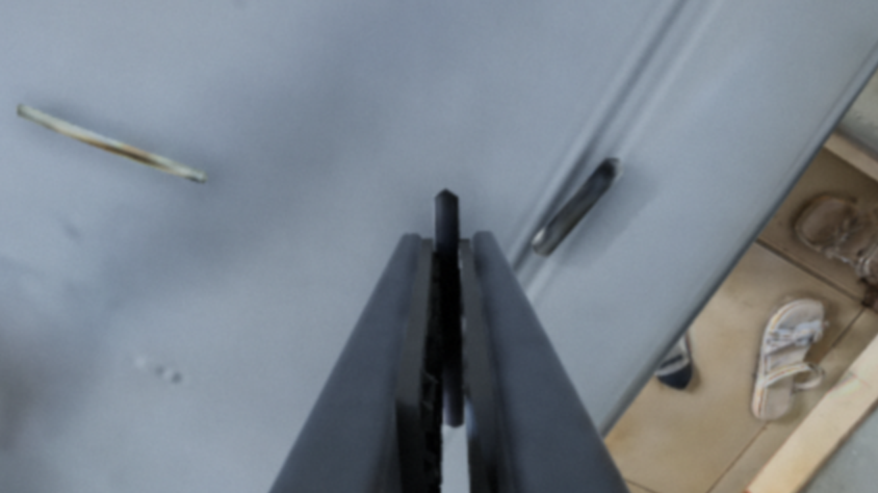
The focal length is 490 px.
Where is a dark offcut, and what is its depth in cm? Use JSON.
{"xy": [584, 205], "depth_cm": 11.6}
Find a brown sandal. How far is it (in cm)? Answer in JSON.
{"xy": [855, 243], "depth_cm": 83.7}
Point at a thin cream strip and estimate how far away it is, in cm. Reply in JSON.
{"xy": [201, 174], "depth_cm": 11.3}
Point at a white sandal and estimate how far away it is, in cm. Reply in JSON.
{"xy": [780, 353], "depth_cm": 90.1}
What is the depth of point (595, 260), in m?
0.124
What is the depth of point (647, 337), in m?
0.131
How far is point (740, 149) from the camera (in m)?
0.117
